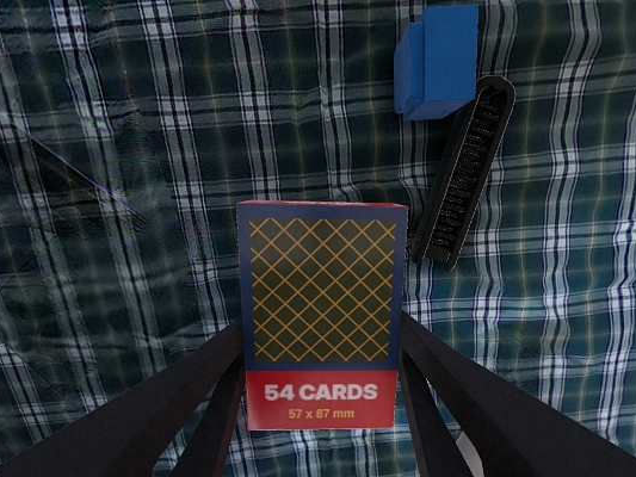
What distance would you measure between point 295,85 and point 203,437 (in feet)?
0.475

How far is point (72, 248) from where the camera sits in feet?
0.496

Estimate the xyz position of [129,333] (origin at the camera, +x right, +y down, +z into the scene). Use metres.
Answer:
(-0.104, 0.053, 0.159)

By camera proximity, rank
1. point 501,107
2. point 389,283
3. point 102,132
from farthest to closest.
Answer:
point 102,132, point 501,107, point 389,283

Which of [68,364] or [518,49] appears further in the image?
[68,364]

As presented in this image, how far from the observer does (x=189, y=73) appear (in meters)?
0.132

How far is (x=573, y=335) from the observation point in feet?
0.476

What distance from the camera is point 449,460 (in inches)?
3.02

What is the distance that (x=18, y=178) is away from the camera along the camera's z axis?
0.145 meters

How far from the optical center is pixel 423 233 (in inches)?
5.09

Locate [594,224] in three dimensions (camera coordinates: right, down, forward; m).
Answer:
(0.151, -0.007, 0.137)

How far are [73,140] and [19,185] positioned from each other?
3.7cm

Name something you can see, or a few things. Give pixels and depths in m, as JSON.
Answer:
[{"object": "black hair clip", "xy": [462, 216], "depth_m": 0.128}, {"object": "blue toy block", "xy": [424, 67], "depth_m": 0.097}]

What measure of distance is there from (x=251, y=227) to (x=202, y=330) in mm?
94

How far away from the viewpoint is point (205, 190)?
0.470ft

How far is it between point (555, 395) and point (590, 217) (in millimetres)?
108

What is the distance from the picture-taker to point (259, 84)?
132 mm

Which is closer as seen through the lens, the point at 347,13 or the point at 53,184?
the point at 347,13
